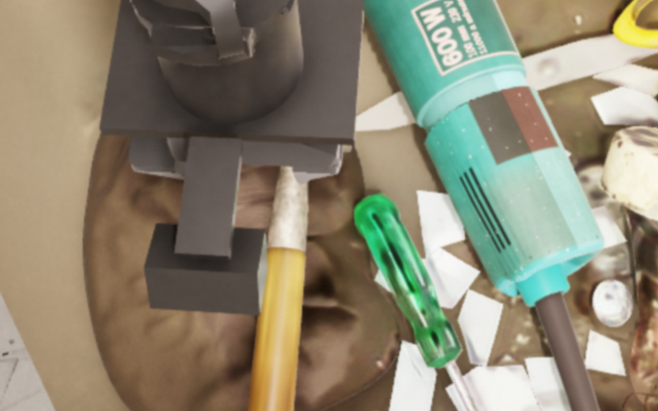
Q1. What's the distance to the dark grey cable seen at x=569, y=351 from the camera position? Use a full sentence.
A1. Relative to the camera, the dark grey cable seen at x=569, y=351 sits at a depth of 601 mm.

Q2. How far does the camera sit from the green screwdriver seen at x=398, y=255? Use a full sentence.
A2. The camera sees the green screwdriver seen at x=398, y=255 at a depth of 622 mm.

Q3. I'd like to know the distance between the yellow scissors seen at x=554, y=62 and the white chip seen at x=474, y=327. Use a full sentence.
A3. The yellow scissors seen at x=554, y=62 and the white chip seen at x=474, y=327 are 167 mm apart.

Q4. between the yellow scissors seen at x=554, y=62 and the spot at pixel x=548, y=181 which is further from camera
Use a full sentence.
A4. From the camera's viewpoint, the farther of the yellow scissors seen at x=554, y=62 and the spot at pixel x=548, y=181 is the yellow scissors seen at x=554, y=62.

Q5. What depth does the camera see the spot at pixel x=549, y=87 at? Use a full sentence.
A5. The spot at pixel x=549, y=87 appears at a camera distance of 680 mm.

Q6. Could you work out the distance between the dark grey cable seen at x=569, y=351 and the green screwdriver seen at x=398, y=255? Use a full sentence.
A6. The vector from the dark grey cable seen at x=569, y=351 to the green screwdriver seen at x=398, y=255 has a length of 103 mm.

